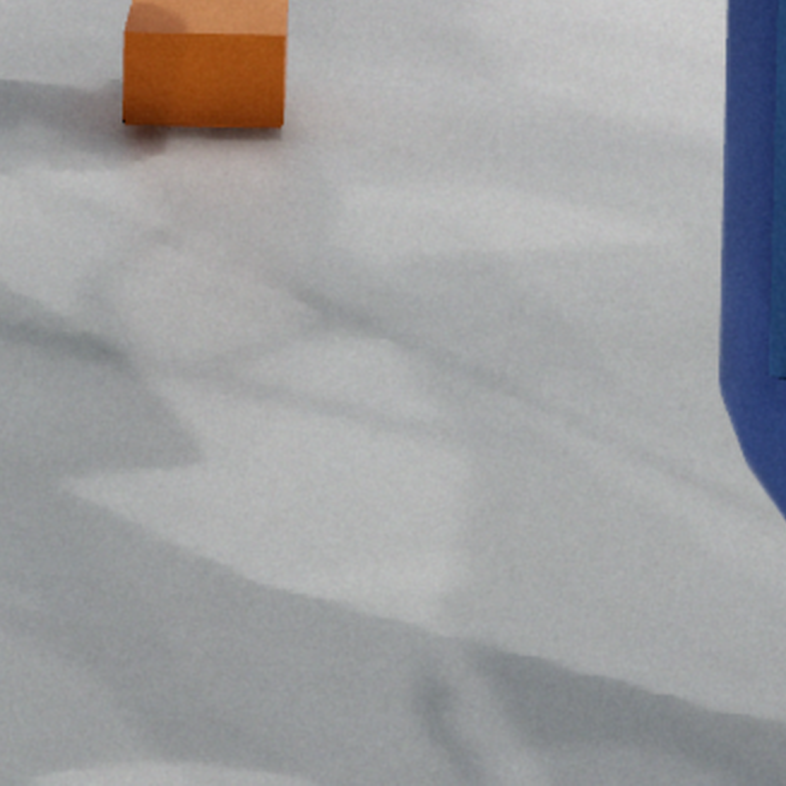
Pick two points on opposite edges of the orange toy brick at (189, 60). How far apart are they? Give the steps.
Real size ≈ 1.6 cm
Edges: (122, 60), (288, 60)
Apparent size = 288 - 122 = 166 px
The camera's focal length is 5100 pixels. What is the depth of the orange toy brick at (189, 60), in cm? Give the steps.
Depth = focal length · real size / apparent size = 5100 · 1.6 / 166 = 49.2 cm
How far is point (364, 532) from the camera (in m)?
0.377
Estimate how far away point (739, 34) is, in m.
0.278
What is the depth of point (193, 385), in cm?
41.5
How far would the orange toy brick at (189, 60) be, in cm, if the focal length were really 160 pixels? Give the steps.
Depth = focal length · real size / apparent size = 160 · 1.6 / 166 = 1.5 cm
